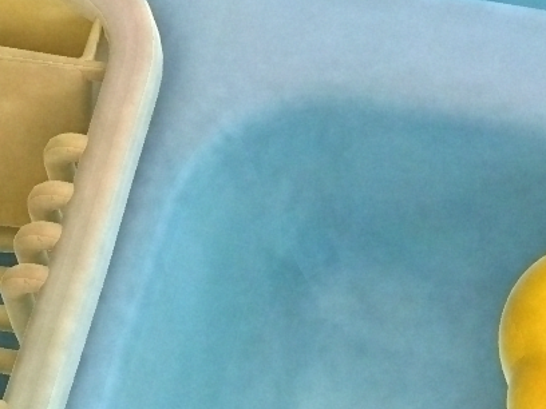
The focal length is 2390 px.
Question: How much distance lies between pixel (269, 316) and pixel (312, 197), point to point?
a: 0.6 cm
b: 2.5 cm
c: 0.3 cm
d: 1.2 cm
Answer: b

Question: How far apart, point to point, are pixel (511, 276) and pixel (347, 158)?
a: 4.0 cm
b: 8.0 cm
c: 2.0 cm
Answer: a

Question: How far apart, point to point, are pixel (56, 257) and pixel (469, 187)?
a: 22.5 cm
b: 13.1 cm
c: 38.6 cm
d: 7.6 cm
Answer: d

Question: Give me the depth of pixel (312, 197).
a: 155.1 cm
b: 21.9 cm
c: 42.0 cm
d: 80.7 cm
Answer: c

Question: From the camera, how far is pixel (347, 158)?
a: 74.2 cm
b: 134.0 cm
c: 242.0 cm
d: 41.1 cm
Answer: d

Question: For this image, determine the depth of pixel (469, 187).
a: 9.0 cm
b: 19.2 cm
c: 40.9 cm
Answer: c

